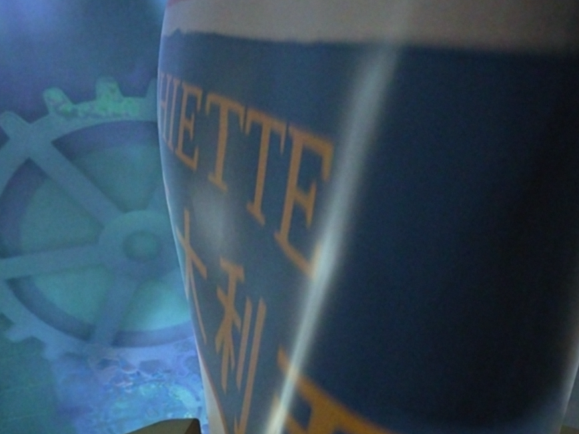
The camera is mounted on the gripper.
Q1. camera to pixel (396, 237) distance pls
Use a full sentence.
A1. The depth of pixel (396, 237) is 3.2 cm.

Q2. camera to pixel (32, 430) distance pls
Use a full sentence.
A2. The depth of pixel (32, 430) is 54.2 cm.

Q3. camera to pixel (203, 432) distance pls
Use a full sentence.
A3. The depth of pixel (203, 432) is 59.8 cm.

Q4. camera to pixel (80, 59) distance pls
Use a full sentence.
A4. The depth of pixel (80, 59) is 38.1 cm.

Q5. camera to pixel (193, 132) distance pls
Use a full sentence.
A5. The depth of pixel (193, 132) is 6.7 cm.

